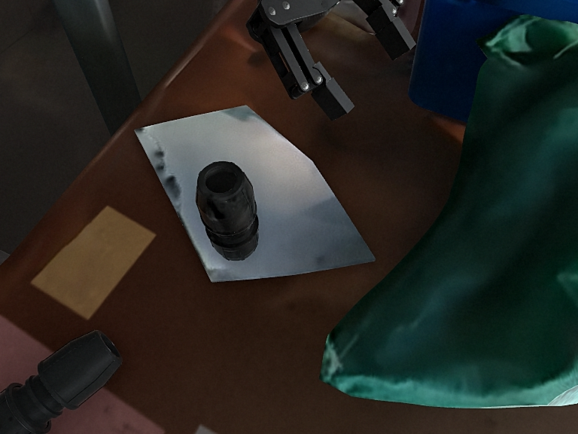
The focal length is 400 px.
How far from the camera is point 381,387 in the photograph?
0.255 meters

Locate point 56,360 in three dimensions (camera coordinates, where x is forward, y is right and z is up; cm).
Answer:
(30.5, -17.5, -10.8)

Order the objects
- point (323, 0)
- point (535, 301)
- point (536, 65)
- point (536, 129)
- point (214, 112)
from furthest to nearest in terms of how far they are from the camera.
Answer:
point (214, 112), point (536, 65), point (536, 129), point (535, 301), point (323, 0)

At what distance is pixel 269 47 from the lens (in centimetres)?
23.3

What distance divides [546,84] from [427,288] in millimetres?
189

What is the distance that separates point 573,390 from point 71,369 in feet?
1.103

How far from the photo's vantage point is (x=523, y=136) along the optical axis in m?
0.310

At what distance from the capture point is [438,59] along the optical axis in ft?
1.380

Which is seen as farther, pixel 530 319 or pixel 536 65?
pixel 536 65

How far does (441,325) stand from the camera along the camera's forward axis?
268 mm

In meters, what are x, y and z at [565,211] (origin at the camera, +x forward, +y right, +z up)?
(0.269, 0.184, 0.004)

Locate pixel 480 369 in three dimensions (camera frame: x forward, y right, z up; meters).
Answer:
(0.247, 0.117, -0.093)

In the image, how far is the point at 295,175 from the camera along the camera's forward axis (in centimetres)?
43.0

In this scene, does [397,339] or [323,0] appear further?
[397,339]

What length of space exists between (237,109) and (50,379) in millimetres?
327

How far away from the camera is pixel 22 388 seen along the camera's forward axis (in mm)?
303

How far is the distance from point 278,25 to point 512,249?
0.702 ft

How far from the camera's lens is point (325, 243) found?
0.388 meters

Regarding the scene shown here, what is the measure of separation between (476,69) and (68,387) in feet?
1.515

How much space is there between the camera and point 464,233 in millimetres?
318

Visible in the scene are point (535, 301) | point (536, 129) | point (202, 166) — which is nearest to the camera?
point (535, 301)

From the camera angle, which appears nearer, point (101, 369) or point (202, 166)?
point (101, 369)

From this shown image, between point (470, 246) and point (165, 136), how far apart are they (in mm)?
334
